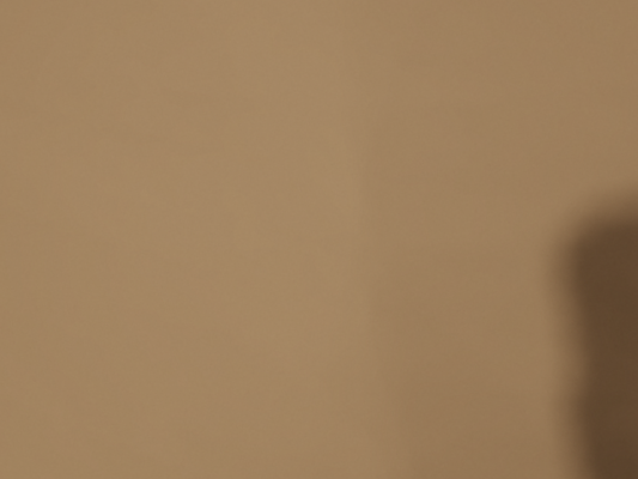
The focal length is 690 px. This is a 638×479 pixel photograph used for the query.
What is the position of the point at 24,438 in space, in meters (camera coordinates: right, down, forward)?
(-0.060, 0.041, 0.148)

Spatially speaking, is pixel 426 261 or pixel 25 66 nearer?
pixel 426 261

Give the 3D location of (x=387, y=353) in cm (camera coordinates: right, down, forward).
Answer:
(1.1, 1.9, 11.3)

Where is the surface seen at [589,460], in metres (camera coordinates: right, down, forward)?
(0.042, 0.034, 0.103)

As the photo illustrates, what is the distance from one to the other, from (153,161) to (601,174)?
0.074 m

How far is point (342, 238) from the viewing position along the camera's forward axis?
0.368ft

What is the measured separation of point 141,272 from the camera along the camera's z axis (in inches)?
5.06

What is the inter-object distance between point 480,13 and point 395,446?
2.78 inches

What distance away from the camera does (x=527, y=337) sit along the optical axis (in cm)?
10.4

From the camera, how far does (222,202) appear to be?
11.9cm

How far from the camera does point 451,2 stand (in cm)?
9.9

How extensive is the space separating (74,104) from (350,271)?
59 mm

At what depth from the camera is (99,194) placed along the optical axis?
12.9cm

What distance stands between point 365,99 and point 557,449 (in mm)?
62

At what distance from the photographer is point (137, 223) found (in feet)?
0.416

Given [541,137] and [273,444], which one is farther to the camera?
[273,444]

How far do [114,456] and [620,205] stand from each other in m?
0.106

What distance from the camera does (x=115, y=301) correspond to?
132mm

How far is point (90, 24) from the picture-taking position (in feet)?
0.402
